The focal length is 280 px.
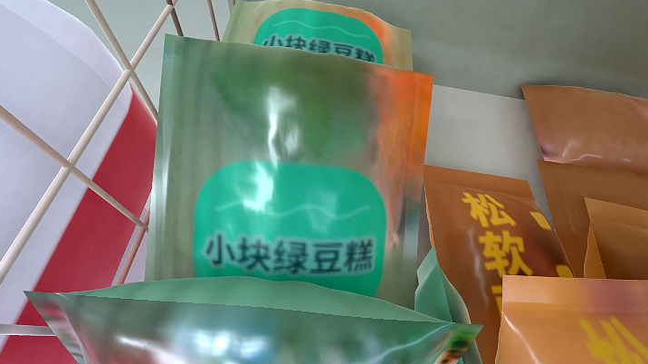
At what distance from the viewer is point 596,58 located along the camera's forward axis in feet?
0.88

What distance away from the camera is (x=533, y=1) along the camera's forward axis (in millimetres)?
229

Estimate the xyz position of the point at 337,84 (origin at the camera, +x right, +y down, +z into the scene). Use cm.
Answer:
(0.5, -3.8, 11.1)

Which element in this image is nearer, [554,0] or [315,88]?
[315,88]

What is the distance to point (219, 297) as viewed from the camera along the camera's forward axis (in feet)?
0.29

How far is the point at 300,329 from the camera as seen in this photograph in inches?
3.25

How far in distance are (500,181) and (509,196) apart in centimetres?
1.8

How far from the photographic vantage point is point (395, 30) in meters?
0.21

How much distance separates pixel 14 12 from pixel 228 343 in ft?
0.47

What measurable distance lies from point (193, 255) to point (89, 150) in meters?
0.07

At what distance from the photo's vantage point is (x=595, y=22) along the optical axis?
239 millimetres

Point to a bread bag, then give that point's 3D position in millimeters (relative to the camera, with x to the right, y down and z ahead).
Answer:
[613, 130], at (263, -47, 257)

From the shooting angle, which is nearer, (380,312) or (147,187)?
(380,312)

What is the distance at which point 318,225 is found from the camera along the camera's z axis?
0.346 ft

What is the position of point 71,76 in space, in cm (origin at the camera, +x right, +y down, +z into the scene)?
(-10.8, -4.5, 12.2)

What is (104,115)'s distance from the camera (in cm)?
11.1

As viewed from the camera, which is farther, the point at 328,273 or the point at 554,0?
the point at 554,0

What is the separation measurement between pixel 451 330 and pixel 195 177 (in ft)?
0.35
